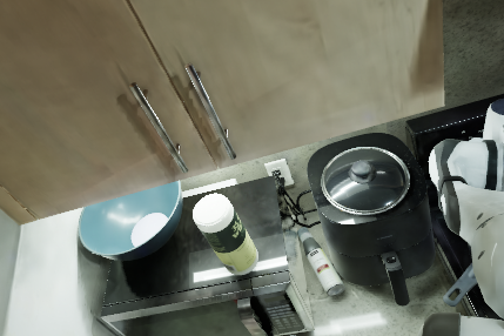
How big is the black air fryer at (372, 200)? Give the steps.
Actual span ≈ 29.5 cm
Edge pixels: (354, 136), (387, 252)
Apparent span = √((387 − 354)² + (252 − 136)²) = 121 px
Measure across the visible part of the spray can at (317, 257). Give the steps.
Actual span ≈ 21.0 cm
Edge pixels: (300, 228), (338, 294)
Apparent span = √((338 − 300)² + (294 − 228)²) = 76 px
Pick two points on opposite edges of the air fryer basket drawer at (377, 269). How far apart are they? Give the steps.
Actual span ≈ 22.7 cm
Edge pixels: (340, 274), (432, 263)
Apparent span = √((432 − 340)² + (274 − 263)²) = 93 px
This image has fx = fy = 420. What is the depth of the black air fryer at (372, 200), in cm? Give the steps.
Depth = focal length × actual span / apparent span = 420 × 29.5 / 121 = 102.4 cm
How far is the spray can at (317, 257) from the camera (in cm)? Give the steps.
Depth = focal length × actual span / apparent span = 420 × 21.0 / 76 = 116.1 cm
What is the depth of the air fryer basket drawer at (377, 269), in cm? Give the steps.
Depth = focal length × actual span / apparent span = 420 × 22.7 / 93 = 102.5 cm
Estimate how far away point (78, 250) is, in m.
1.071
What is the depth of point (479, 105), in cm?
98.2
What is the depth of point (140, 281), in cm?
105.4
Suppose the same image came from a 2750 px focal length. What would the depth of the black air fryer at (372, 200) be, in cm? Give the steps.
Depth = focal length × actual span / apparent span = 2750 × 29.5 / 121 = 670.5 cm
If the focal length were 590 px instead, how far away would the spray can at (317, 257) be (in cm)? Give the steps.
Depth = focal length × actual span / apparent span = 590 × 21.0 / 76 = 163.0 cm
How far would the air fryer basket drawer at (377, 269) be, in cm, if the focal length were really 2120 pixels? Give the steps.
Depth = focal length × actual span / apparent span = 2120 × 22.7 / 93 = 517.5 cm
